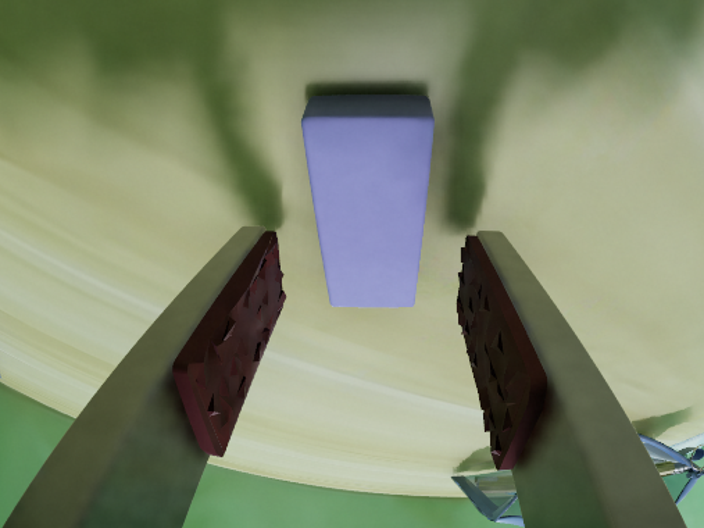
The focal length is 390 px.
Pixel [583, 414] is how far from the camera? A rough figure will do.
3 cm
Could you estimate how much farther the purple eraser at [381, 238] is from the camera than pixel [628, 4]?
A. 17 cm
B. 6 cm
C. 10 cm
D. 3 cm
D.
Judge whether pixel [635, 398] lies more than 11 cm away from the camera.
A. Yes
B. No
A.
What's the camera depth reading for pixel [34, 360]?
A. 10 cm
B. 20 cm
B.
Does pixel [610, 253] lie beyond 16 cm of the camera?
A. Yes
B. No
B.
Compute the depth of pixel [275, 432] in camera coordinates.
A. 38 cm
B. 23 cm
C. 64 cm
B.
From the camera, how far is pixel [43, 270]?
A. 35 cm
B. 11 cm
C. 20 cm
B.
how far away is pixel [610, 253] from the purple eraser at [381, 238]
A. 6 cm
B. 2 cm
C. 4 cm
A.
